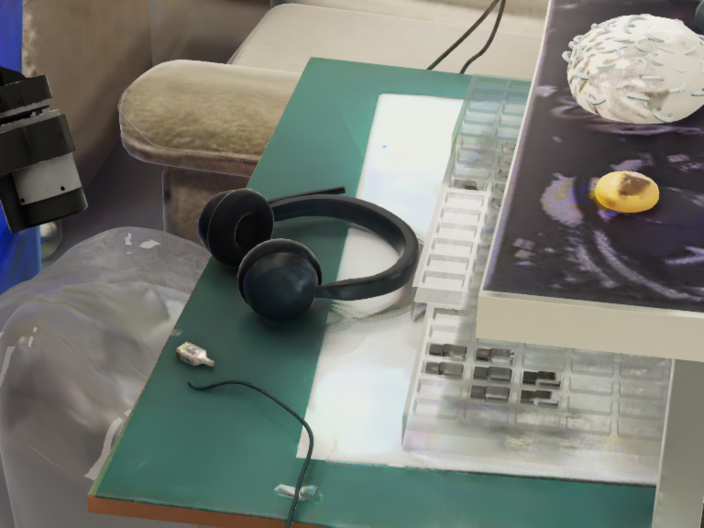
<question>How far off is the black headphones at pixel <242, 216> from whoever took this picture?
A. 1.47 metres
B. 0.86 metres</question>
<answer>A.</answer>
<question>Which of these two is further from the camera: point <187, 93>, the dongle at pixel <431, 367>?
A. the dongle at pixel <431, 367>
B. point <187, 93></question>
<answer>B.</answer>
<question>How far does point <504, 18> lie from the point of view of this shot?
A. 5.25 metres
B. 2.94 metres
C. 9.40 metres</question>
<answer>B.</answer>
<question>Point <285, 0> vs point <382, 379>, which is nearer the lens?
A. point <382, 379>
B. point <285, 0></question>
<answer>A.</answer>
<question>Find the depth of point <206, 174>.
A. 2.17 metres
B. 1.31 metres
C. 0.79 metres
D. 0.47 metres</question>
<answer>A.</answer>
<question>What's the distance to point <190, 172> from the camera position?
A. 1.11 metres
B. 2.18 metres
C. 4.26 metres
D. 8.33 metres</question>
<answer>B.</answer>
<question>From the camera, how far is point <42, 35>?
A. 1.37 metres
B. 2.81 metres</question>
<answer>B.</answer>
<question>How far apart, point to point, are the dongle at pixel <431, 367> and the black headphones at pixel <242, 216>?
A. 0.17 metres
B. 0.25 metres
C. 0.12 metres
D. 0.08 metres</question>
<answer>B.</answer>
